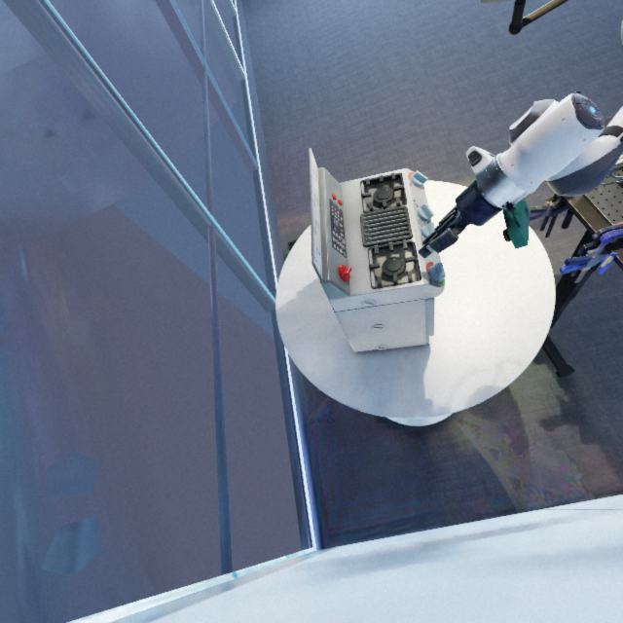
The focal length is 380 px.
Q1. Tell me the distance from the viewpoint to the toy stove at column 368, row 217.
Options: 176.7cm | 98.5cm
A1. 98.5cm

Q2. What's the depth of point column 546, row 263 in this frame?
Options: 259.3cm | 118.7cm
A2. 118.7cm

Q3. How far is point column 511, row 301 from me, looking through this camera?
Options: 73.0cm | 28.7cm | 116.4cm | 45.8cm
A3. 116.4cm

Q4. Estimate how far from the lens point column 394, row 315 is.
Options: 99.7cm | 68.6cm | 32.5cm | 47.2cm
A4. 99.7cm

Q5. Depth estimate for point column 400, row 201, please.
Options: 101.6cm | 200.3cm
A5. 101.6cm

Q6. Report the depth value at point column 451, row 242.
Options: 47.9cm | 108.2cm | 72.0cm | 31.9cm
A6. 72.0cm

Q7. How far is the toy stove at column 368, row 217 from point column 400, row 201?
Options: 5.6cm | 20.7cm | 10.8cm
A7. 10.8cm

